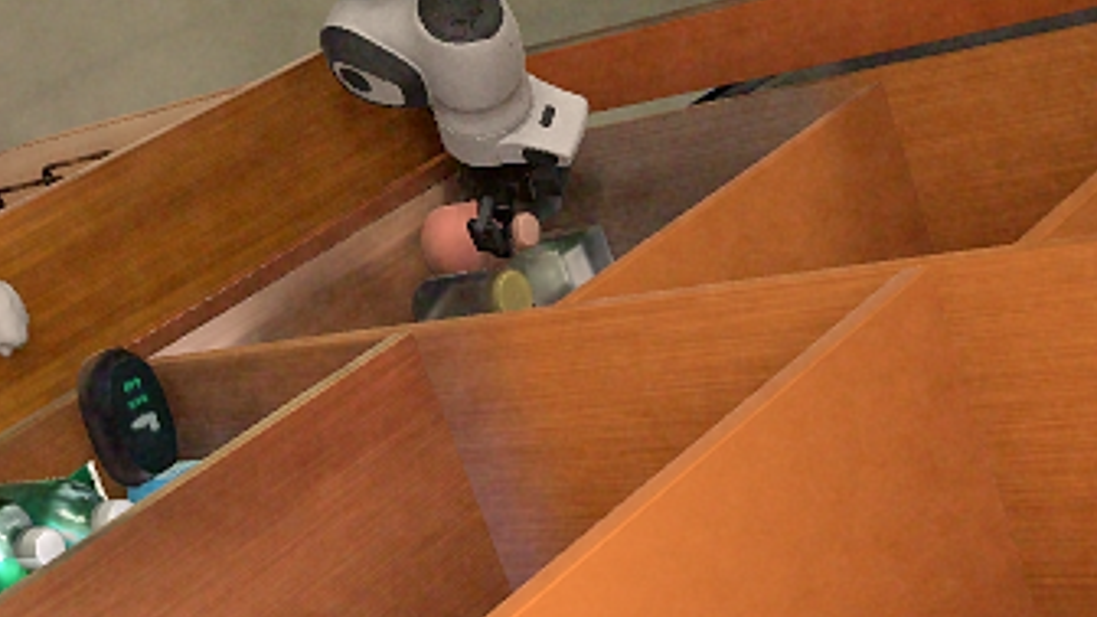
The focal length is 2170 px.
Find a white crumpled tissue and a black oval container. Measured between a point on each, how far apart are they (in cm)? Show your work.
White crumpled tissue: at (1, 328), depth ≈ 177.2 cm
Black oval container: at (142, 426), depth ≈ 184.2 cm
Offset across the image ≈ 13.1 cm
Depth offset = 184.2 - 177.2 = 7.0 cm
Distance = √(offset across the image² + depth offset²) = √(13.1² + 7.0²) = 14.9 cm
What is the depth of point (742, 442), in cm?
118.3
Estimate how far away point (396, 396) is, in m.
1.630
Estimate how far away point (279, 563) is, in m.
1.539
